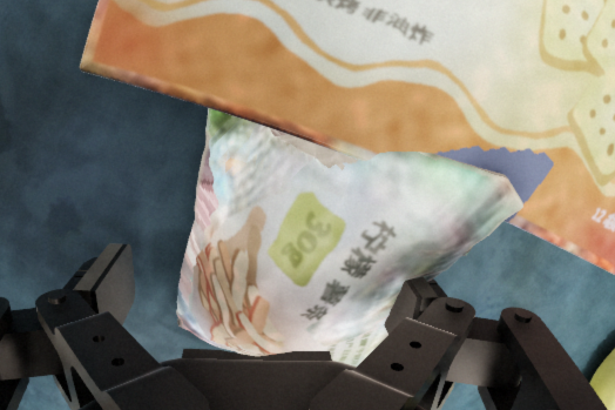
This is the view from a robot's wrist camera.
Where does the surface at [15, 226] lie vertically with respect to the gripper's line of approach, according to the wrist camera? In m, please.
=> 0.012 up
Could you tell me how far to the left or right the surface at [15, 226] is from the fingers? In m, please.
=> 0.097 to the left
How far is the surface at [15, 226] beyond where the jaws currently end, along the gripper axis? In m, please. Just the number.
=> 0.011
